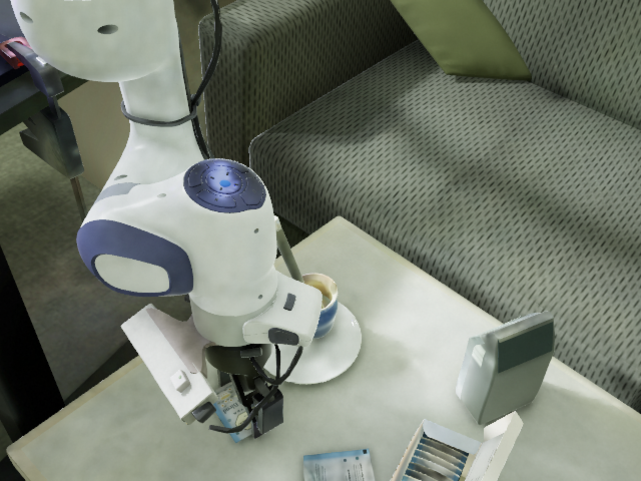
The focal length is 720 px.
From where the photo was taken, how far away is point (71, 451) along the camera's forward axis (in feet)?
2.688

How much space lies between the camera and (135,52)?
1.657 feet

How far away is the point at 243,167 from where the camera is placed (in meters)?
0.639

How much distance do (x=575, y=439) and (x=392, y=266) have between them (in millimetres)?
342

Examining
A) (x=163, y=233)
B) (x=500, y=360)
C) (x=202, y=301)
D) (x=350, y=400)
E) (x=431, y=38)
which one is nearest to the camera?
(x=163, y=233)

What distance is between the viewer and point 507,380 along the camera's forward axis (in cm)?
79.9

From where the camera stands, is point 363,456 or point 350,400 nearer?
point 363,456

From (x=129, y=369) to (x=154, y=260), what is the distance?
32.3 centimetres

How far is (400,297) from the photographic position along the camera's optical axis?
3.267 ft

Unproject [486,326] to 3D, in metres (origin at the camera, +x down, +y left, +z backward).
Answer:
(0.116, -0.224, -0.962)

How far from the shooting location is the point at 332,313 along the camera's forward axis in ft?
2.943

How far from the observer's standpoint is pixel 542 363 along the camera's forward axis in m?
0.811

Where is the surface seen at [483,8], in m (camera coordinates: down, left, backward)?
(-0.454, -0.319, -1.395)

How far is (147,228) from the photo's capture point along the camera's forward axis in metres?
0.629

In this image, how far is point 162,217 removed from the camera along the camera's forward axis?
0.622m

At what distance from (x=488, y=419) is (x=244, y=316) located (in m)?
0.348

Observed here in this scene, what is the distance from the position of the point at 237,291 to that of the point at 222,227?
0.079m

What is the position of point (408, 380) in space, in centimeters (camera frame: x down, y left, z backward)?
(17.6, -11.0, -89.7)

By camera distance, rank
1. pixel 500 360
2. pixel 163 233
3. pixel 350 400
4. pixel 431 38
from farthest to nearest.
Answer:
pixel 431 38 → pixel 350 400 → pixel 500 360 → pixel 163 233

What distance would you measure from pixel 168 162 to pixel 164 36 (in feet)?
0.604

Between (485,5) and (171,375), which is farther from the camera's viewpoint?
(485,5)

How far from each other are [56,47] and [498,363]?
0.527m

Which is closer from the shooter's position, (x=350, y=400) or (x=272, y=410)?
(x=272, y=410)
